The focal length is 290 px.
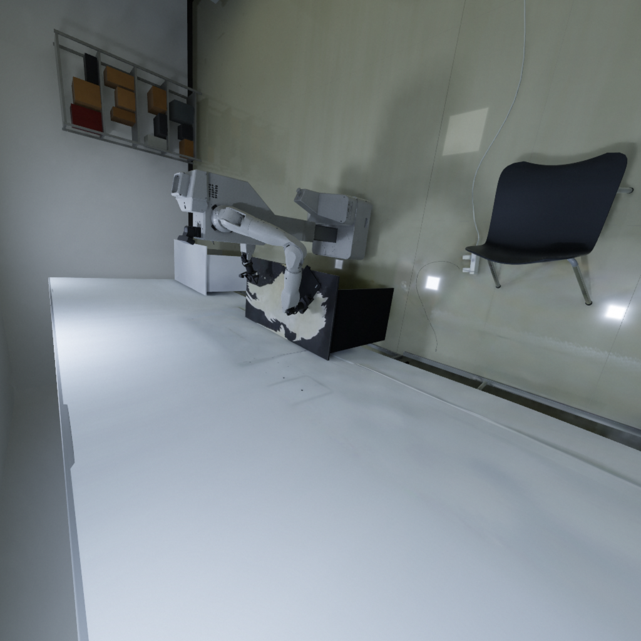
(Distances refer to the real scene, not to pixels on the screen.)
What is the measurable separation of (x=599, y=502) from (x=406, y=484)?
64.5 cm

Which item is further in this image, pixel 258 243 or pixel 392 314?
pixel 392 314

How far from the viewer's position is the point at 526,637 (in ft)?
2.00

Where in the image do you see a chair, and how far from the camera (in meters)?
(558,228), 1.269 meters

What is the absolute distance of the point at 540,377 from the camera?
173.6cm

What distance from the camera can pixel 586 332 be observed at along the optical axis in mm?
1567

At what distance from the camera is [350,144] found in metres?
2.62

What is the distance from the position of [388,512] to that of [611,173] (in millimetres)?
1495

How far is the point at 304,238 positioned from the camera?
224.9cm

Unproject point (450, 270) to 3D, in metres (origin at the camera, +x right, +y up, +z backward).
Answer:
(0.935, 0.363, -2.068)

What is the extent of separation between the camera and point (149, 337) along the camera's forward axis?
6.665 ft

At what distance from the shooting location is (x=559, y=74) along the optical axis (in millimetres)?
1546

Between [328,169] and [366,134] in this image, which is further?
[328,169]

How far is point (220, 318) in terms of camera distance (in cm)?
269.3

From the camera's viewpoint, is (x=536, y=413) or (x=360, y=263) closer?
(x=536, y=413)

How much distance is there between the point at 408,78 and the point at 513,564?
283.7cm

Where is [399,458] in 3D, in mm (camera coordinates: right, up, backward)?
(302, -530, -1103)

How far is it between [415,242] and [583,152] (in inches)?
39.83
